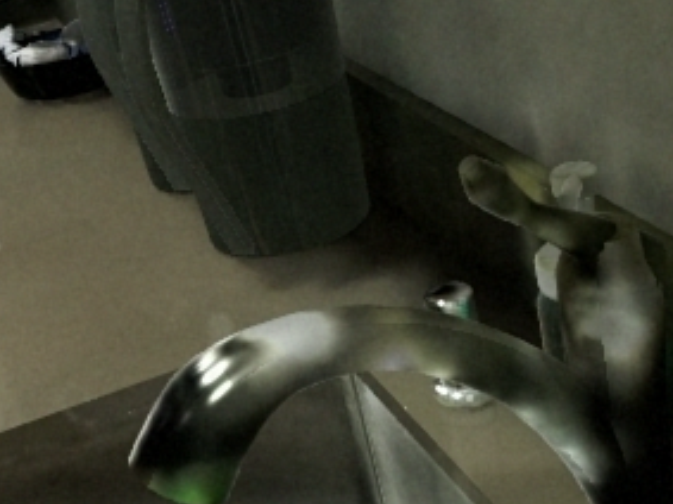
Q: How far does the camera sit from the spot at pixel (217, 307)?
A: About 0.989 m
Q: How far does the camera sit from the tap lever seen at (550, 222)?
A: About 0.536 m
Q: How far does the camera sit from the spot at pixel (424, 67)?
A: About 0.986 m
Q: How far does the camera sit from the water pitcher seen at (281, 191)?
A: About 1.023 m
Q: How far does the camera sit from the spot at pixel (84, 498)?
A: About 0.920 m
